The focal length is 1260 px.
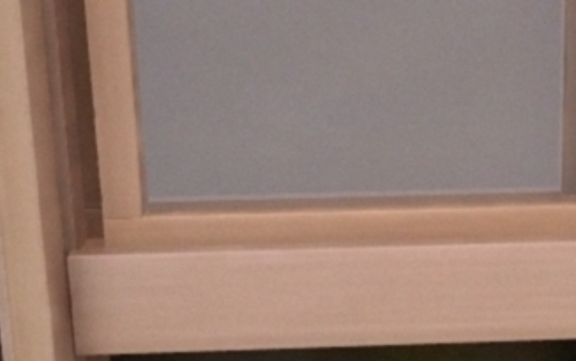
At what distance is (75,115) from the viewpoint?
14.0 centimetres

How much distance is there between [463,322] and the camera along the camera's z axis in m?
0.137

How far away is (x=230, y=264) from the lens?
0.136 m

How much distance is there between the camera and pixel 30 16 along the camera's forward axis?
0.128 m

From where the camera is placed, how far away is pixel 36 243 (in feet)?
0.429

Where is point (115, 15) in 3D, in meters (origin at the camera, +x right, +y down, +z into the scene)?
(-0.018, -0.017, 0.133)

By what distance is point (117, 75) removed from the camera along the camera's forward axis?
13.5 cm

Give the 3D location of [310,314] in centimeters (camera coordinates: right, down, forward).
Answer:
(0.2, 1.4, 13.8)

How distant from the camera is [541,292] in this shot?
0.445 feet

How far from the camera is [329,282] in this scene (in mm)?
136

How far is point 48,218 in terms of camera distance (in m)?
0.133
